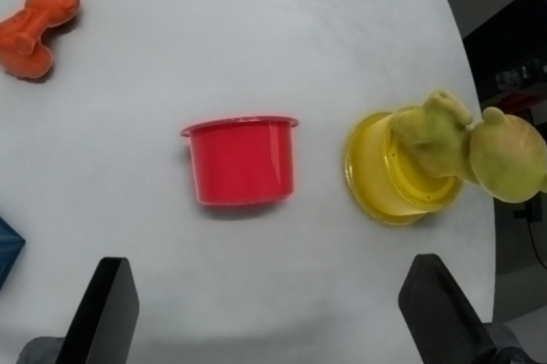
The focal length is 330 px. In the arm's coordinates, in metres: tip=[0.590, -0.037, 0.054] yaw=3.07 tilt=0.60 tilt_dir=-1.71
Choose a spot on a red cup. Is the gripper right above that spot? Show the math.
Red cup: at (264, 166)
Where the gripper would land: (243, 237)
Gap right in the picture ≈ 0.006 m
Gap up in the picture ≈ 0.038 m
Picture right, in the arm's axes = (cos(yaw), sin(yaw)) = (cos(3.07), sin(3.07)) = (-0.997, 0.072)
Picture up, in the arm's axes = (-sin(yaw), cos(yaw)) = (-0.072, -0.997)
Move = gap right * picture right + gap up * picture up = 0.006 * (-0.997, 0.072) + 0.038 * (-0.072, -0.997) = (-0.009, -0.037) m
New position = tip + move = (0.590, -0.037) + (-0.009, -0.037) = (0.581, -0.074) m
Length of the move = sqrt((-0.009)^2 + (-0.037)^2) = 0.038 m
Lined up (within 0.02 m)? 0.038 >= 0.02, so no
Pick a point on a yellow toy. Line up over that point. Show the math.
Yellow toy: at (508, 176)
Where the gripper would land: (243, 237)
Gap right in the picture ≈ 0.114 m
Gap up in the picture ≈ 0.029 m
Picture right, in the arm's axes = (cos(yaw), sin(yaw)) = (cos(3.07), sin(3.07)) = (-0.997, 0.072)
Picture up, in the arm's axes = (-sin(yaw), cos(yaw)) = (-0.072, -0.997)
Move = gap right * picture right + gap up * picture up = 0.114 * (-0.997, 0.072) + 0.029 * (-0.072, -0.997) = (-0.116, -0.021) m
New position = tip + move = (0.590, -0.037) + (-0.116, -0.021) = (0.474, -0.058) m
Length of the move = sqrt((-0.116)^2 + (-0.021)^2) = 0.118 m
Lined up before the move (within 0.02 m)? 0.118 >= 0.02, so no
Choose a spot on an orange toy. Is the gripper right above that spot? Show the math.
Orange toy: at (32, 57)
Where the gripper would land: (243, 237)
Gap right in the picture ≈ -0.153 m
Gap up in the picture ≈ 0.129 m
Picture right, in the arm's axes = (cos(yaw), sin(yaw)) = (cos(3.07), sin(3.07)) = (-0.997, 0.072)
Picture up, in the arm's axes = (-sin(yaw), cos(yaw)) = (-0.072, -0.997)
Move = gap right * picture right + gap up * picture up = -0.153 * (-0.997, 0.072) + 0.129 * (-0.072, -0.997) = (0.143, -0.140) m
New position = tip + move = (0.590, -0.037) + (0.143, -0.140) = (0.733, -0.177) m
Length of the move = sqrt(0.143^2 + (-0.140)^2) = 0.200 m
Lined up (within 0.02 m)? 0.200 >= 0.02, so no
